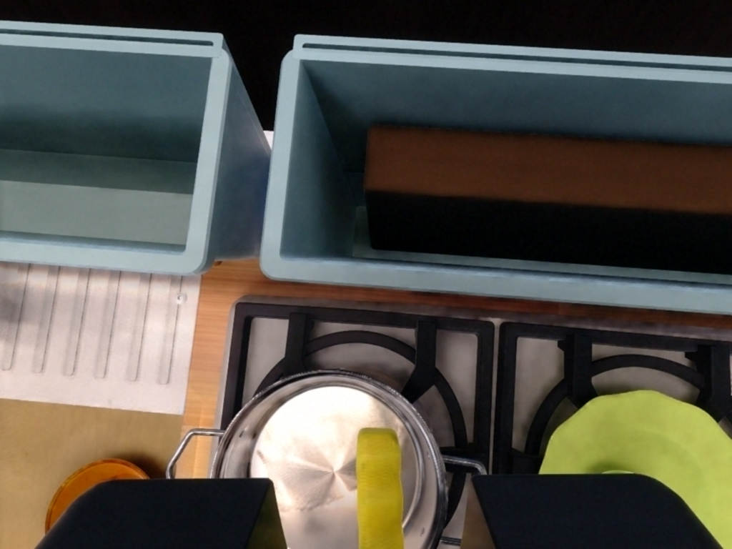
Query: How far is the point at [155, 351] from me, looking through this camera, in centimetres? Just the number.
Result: 26.3
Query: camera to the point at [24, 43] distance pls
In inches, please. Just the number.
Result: 4.2
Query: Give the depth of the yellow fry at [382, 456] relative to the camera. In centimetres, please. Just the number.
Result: 13.7
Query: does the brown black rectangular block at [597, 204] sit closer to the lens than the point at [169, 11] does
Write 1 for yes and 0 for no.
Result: 1
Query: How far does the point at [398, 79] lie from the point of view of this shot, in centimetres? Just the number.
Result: 11.0
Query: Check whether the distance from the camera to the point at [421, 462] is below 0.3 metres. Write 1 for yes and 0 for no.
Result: 1
